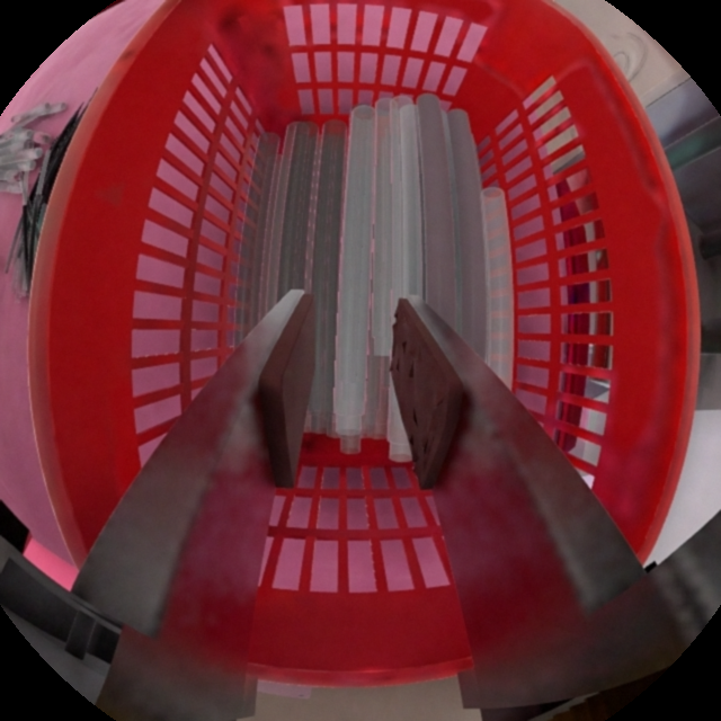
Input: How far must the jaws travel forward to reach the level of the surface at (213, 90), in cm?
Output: 2.4
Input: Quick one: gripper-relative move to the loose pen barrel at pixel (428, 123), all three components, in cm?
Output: right 2.9, up 6.9, forward 4.0
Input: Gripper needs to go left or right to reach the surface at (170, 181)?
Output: left
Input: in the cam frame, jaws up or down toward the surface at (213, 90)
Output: up
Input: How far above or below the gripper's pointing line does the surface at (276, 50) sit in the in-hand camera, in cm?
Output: up 10.9
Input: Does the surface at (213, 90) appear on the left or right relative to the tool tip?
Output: left
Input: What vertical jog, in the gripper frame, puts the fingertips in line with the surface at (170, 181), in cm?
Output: up 6.1
